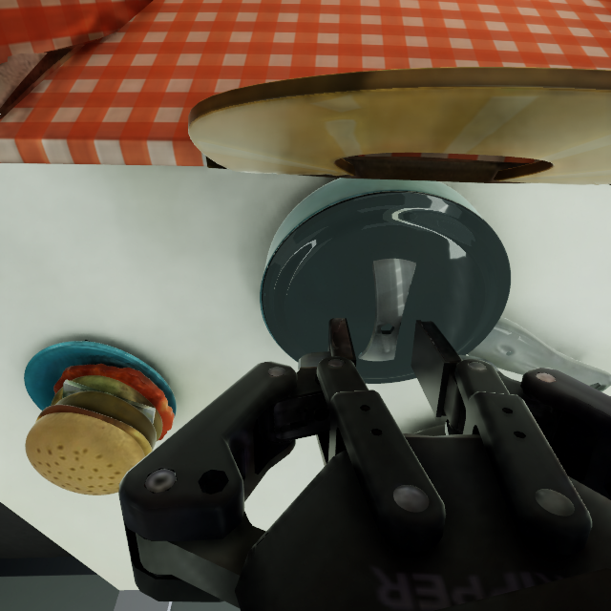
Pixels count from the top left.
**Give me the direct distance from the toy hamburger at x=100, y=419 to the surface at x=60, y=37. Report lengths in centimetres.**
About 19.7 centimetres

**Let me know the depth of the surface at x=60, y=37. Report lengths in centimetres.**
About 8.8 centimetres

**Please verify whether the lens is less than 2.6 centimetres from the surface at x=345, y=77. Return a boolean.**
False

**Based on this photo, what's the distance between the surface at x=274, y=489 and the surface at x=164, y=528? Report lengths in centimetres.**
About 32.0 centimetres

